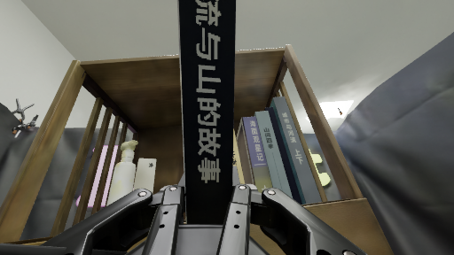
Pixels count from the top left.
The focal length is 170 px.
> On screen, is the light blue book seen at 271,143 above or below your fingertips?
In the 2D image, the light blue book seen at 271,143 is above the fingertips.
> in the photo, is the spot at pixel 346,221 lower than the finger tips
Yes.
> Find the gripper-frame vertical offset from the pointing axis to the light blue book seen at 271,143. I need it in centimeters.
You'd move 4.3 cm down.
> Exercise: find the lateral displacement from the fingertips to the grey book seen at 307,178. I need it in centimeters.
About 19.3 cm right, I think.
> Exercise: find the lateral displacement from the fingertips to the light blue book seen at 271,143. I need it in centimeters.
About 12.6 cm right, I think.
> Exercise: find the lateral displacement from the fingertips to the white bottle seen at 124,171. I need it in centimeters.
About 20.5 cm left, I think.
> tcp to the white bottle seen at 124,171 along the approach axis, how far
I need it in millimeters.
194 mm ahead.
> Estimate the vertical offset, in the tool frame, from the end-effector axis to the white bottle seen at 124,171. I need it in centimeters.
It's 8.7 cm down.
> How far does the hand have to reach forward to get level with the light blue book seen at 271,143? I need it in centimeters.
Looks like 24.7 cm.
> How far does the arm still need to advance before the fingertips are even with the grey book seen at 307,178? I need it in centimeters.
19.3 cm.
